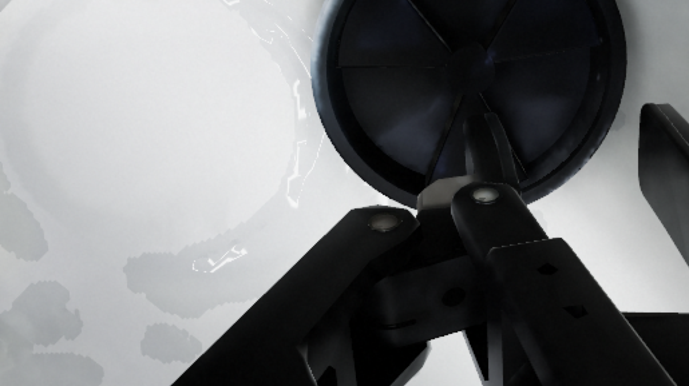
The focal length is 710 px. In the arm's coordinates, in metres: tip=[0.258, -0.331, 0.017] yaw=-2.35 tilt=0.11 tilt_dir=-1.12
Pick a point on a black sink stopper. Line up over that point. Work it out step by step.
Black sink stopper: at (428, 14)
Where the gripper would land: (531, 98)
Offset right in the picture ≈ -0.029 m
Offset up in the picture ≈ 0.028 m
Picture right, in the arm's axes = (cos(yaw), sin(yaw)) = (cos(-2.35), sin(-2.35)) = (-0.703, -0.711)
Picture up, in the arm's axes = (-sin(yaw), cos(yaw)) = (0.711, -0.703)
Move = offset right × picture right + offset up × picture up = -0.029 × (-0.703, -0.711) + 0.028 × (0.711, -0.703) = (0.040, 0.001) m
Goal = tip + move = (0.258, -0.331) + (0.040, 0.001) = (0.298, -0.330) m
Length of the move = √(0.040² + 0.001²) = 0.040 m
Lined up to begin with (within 0.02 m)? 0.040 ≥ 0.02, so no
